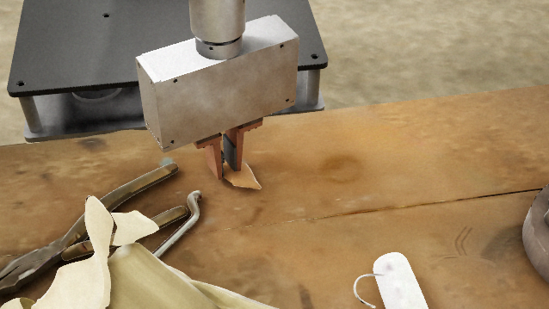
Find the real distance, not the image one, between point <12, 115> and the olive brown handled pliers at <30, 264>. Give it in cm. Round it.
94 cm
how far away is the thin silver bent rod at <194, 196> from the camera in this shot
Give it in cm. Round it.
67 cm
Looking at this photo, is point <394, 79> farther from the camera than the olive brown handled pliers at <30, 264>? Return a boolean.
true
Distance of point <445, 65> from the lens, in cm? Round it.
160 cm
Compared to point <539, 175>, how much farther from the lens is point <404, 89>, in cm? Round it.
83 cm
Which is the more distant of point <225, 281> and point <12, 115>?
point <12, 115>
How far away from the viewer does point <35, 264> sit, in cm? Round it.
62 cm
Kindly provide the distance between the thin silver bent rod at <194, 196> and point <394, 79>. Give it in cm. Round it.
99 cm
